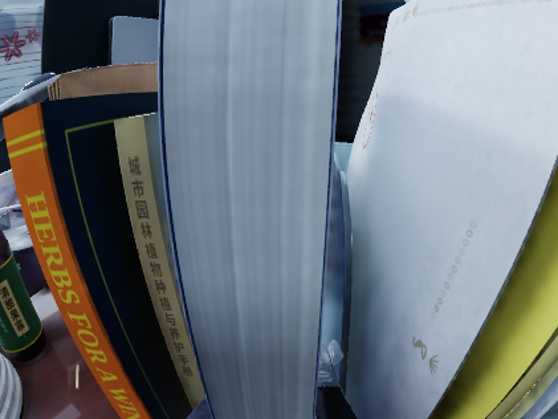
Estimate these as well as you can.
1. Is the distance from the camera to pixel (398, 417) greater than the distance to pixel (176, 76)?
Yes
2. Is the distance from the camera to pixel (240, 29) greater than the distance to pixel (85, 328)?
No
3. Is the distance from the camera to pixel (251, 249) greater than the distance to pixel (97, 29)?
No
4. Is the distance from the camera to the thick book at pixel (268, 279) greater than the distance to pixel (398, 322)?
No
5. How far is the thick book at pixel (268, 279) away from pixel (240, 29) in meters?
0.026
